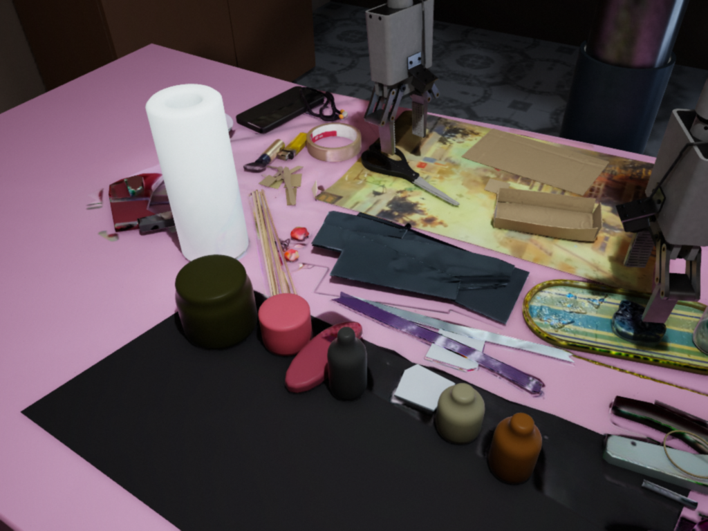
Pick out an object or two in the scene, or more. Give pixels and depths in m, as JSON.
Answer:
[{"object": "small olive bottle", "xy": [464, 406], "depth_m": 0.567}, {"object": "dark blue ornament", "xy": [628, 314], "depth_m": 0.699}, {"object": "dark green jar", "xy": [219, 282], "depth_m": 0.661}, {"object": "dark bottle", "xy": [339, 359], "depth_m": 0.594}, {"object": "dark card", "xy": [328, 234], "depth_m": 0.812}]

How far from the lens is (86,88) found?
1.228 meters

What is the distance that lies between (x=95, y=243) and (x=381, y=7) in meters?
0.512

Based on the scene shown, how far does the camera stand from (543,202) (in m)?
0.877

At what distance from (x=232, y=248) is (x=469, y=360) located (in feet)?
1.127

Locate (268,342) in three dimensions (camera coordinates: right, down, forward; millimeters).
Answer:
(-96, 87, 673)

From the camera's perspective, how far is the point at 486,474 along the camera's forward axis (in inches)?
22.44

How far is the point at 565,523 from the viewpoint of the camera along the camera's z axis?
533 mm

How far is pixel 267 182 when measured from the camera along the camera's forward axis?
0.945m

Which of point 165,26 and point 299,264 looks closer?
point 299,264

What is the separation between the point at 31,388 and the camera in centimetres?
65.8

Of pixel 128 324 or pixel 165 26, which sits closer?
pixel 128 324

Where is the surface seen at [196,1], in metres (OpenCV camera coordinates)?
(-0.554, -0.929, 2.103)

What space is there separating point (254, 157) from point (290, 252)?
28.2cm

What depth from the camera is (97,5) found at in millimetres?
1799

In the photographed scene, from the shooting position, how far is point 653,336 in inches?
26.54

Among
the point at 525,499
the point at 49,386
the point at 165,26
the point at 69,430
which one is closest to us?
the point at 525,499

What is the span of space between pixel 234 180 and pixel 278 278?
13.9cm
